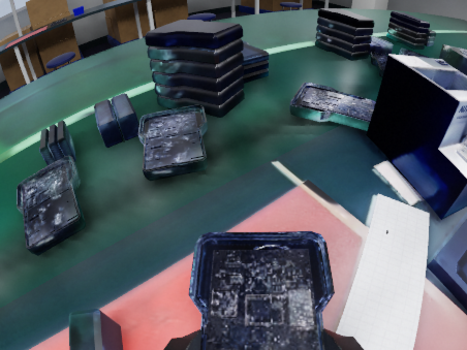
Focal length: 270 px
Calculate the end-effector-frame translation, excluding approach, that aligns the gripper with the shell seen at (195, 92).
Left by 10 cm and up by 28 cm.
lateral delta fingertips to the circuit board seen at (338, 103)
Right by 14 cm.
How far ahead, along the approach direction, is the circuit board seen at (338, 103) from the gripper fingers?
24 cm.
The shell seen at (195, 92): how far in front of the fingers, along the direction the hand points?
22 cm.
